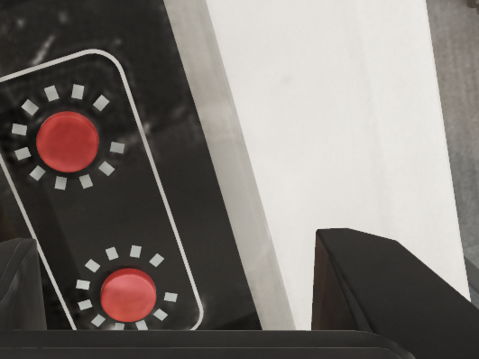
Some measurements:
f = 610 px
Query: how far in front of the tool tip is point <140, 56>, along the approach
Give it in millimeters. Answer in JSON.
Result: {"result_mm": 35}
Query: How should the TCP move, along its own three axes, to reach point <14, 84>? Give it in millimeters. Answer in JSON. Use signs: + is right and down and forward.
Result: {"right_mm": -33, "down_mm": -29, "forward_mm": 32}
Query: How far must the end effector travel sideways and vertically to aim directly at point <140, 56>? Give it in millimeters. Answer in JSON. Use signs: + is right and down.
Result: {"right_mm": -9, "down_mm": -34}
